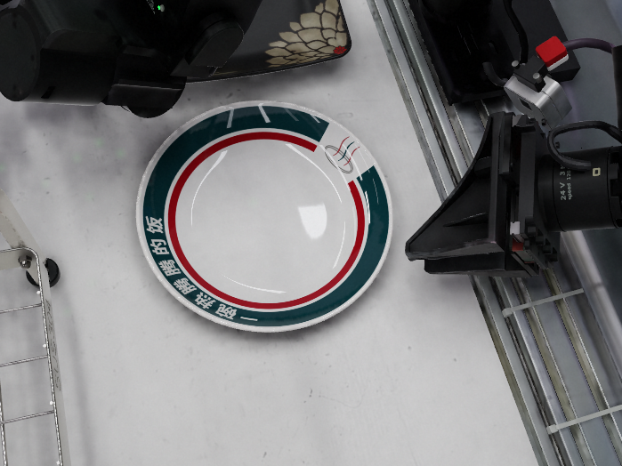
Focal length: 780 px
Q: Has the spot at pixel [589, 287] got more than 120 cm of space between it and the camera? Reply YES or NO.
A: NO
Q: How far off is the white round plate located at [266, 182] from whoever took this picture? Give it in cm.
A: around 66.0 cm
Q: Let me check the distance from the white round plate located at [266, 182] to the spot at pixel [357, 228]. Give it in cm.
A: around 8.6 cm
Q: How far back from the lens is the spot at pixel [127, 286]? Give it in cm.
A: around 61.9 cm
